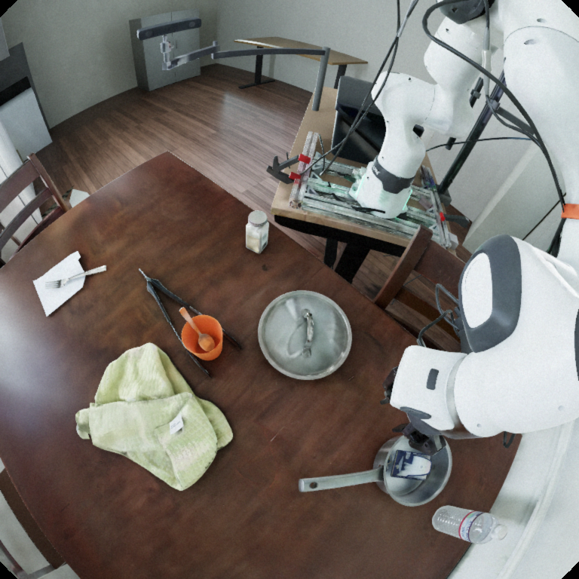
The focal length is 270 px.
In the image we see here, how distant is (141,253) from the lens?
2.096 feet

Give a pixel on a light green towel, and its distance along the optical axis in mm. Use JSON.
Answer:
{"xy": [153, 428], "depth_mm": 409}

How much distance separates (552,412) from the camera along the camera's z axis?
4.10 inches

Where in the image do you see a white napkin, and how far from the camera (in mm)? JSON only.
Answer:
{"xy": [67, 268], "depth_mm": 584}

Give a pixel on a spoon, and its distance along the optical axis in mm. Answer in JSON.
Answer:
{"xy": [206, 342], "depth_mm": 533}

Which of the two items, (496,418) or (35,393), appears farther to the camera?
(35,393)

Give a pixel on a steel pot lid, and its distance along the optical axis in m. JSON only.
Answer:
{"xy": [319, 343], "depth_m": 0.536}

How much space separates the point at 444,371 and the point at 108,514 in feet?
2.104

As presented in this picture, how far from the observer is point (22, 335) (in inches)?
18.57

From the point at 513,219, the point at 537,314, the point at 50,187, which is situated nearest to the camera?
the point at 537,314

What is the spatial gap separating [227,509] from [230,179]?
6.621 ft

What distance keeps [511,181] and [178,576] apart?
8.140 ft

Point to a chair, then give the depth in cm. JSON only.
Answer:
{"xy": [32, 166], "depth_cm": 58.9}

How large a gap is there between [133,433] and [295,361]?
0.341 m

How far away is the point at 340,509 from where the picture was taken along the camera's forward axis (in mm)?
406

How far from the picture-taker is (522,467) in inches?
16.32

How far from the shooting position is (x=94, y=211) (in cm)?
69.7

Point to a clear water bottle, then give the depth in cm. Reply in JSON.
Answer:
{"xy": [464, 519], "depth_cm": 30.8}

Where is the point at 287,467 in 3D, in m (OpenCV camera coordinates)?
(-0.004, 0.336, 0.444)

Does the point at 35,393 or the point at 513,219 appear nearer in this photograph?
the point at 35,393

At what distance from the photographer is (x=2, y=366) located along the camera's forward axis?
0.417 metres

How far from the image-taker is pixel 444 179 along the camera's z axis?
0.821 meters

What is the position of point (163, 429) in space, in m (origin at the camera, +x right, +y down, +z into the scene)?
(-0.228, 0.253, 0.414)
